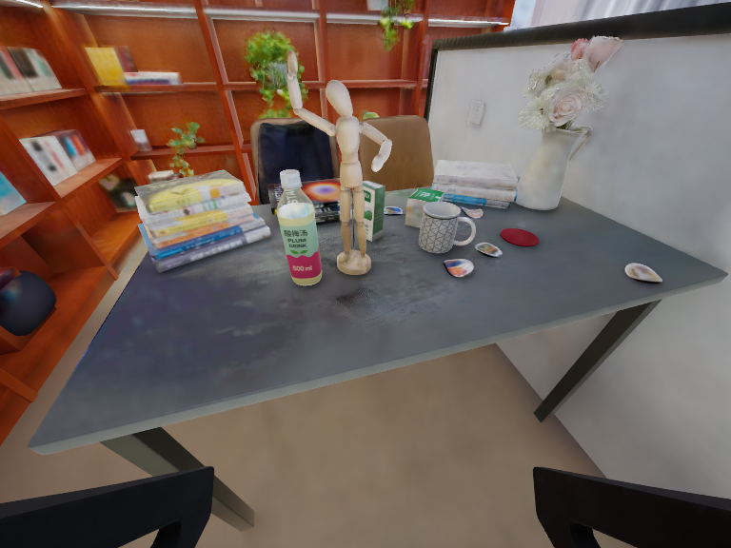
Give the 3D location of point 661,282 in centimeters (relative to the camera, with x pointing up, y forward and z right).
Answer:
(-1.6, 52.4, 58.0)

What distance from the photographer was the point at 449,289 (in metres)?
0.509

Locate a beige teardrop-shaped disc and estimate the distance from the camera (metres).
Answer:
[640, 275], 0.533 metres

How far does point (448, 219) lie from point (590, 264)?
32.1 cm

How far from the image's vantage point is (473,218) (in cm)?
74.0

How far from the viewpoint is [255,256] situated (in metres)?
0.599

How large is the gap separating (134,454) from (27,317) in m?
1.389

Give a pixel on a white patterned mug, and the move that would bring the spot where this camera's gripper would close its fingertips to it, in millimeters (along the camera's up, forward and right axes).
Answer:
(435, 242), offset (137, 503, 150)

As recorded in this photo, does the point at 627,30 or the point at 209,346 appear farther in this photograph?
the point at 627,30

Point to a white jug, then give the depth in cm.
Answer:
(537,179), 74.5 cm

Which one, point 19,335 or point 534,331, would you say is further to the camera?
point 19,335

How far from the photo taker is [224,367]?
1.251ft

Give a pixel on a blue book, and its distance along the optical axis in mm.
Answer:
(163, 252), 541 mm

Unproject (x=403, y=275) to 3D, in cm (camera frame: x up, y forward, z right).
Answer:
(-0.3, 54.4, 7.6)

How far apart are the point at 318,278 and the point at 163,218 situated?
36.1 cm

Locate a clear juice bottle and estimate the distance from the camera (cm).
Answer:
[303, 219], 42.8 cm

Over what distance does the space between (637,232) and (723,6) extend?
43.2 centimetres

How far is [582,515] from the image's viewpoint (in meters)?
0.065

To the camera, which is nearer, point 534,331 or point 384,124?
point 534,331

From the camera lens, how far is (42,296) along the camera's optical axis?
4.188ft

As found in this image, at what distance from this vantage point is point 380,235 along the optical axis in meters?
0.657

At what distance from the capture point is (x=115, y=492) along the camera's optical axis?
52 millimetres

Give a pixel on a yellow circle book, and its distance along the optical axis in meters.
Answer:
[178,194], 0.588 meters
